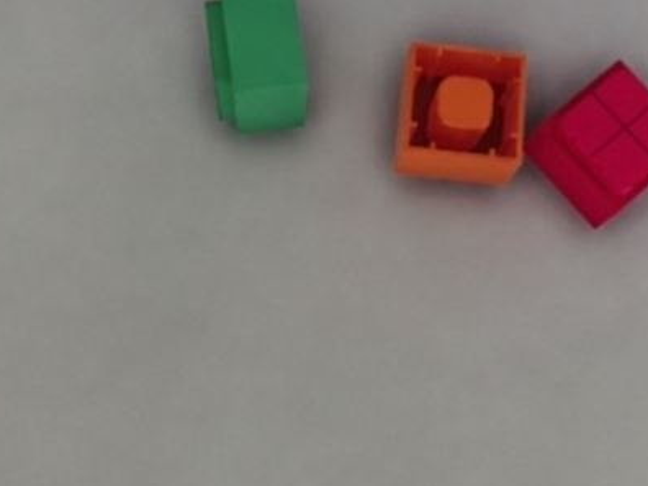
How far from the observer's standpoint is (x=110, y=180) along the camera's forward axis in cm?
27.2

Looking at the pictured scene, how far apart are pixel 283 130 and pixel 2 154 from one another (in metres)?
0.081

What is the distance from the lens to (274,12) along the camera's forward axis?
9.90 inches

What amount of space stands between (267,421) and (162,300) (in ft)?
0.145

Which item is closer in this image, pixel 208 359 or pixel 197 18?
pixel 208 359

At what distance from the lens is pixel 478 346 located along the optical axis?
0.266 meters

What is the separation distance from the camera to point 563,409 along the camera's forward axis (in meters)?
0.263

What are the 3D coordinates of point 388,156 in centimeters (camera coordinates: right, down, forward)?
(1.9, -2.5, 27.8)

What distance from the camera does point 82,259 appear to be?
0.266 m

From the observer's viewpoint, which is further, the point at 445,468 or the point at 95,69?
the point at 95,69

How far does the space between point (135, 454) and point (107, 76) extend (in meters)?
0.109

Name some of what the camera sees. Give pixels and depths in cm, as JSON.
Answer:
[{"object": "orange toy brick", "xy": [437, 126], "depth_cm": 26.1}, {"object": "green toy brick", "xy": [269, 31], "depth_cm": 25.0}, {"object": "red toy brick", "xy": [612, 120], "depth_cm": 25.8}]

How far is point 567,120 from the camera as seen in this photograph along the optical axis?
25.7 centimetres

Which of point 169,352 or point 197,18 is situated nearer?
point 169,352

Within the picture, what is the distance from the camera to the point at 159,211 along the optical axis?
27.1cm

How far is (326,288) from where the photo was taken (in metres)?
0.268

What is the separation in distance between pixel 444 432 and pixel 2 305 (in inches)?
4.95

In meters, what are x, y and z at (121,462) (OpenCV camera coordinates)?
(-0.054, 0.058, 0.254)
